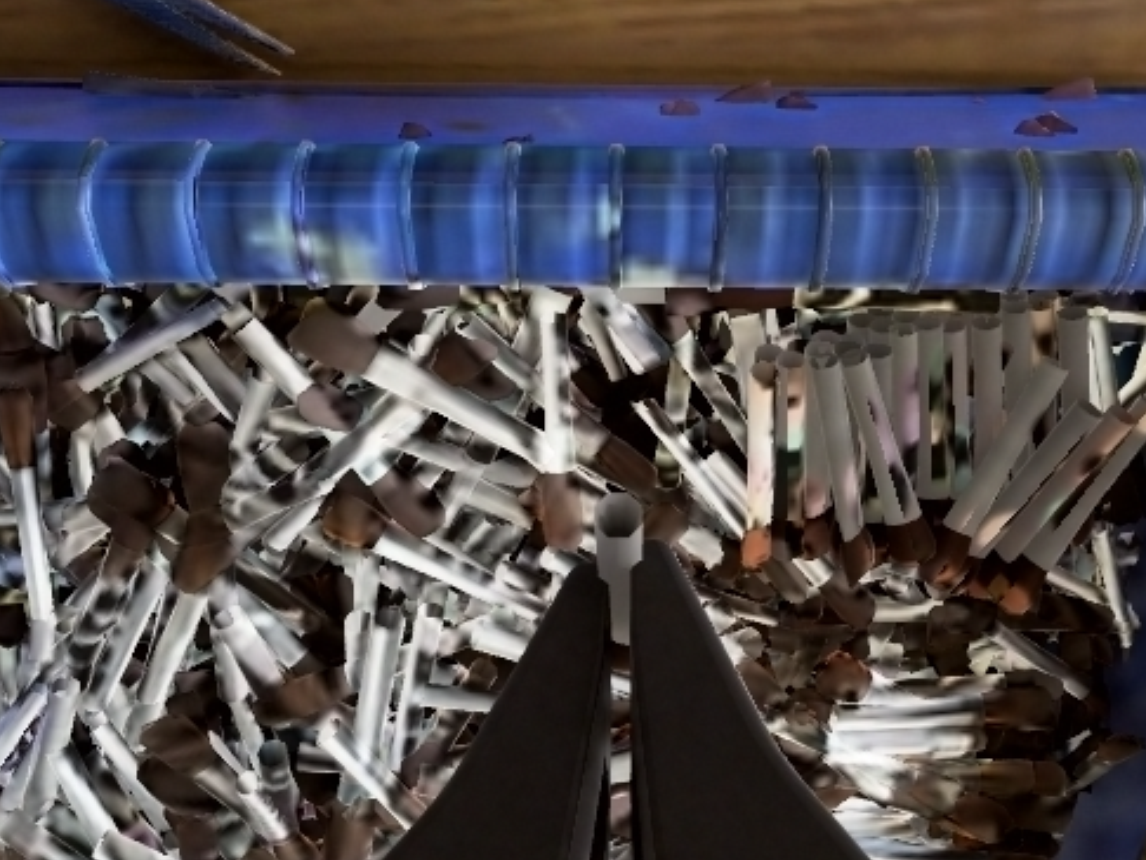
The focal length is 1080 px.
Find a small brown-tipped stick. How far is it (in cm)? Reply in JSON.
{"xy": [1038, 472], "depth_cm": 14.2}
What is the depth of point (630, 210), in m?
0.09
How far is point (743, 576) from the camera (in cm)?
16.8
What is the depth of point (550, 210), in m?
0.09
